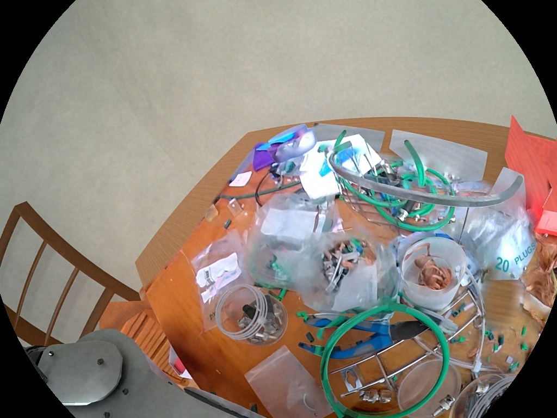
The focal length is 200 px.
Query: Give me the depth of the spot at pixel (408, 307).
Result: 5.3 in
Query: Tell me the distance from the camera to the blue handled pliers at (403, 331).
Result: 5.4 in
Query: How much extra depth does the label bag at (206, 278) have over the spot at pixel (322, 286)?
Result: 3.9 in
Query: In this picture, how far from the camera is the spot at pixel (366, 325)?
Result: 6.3 in
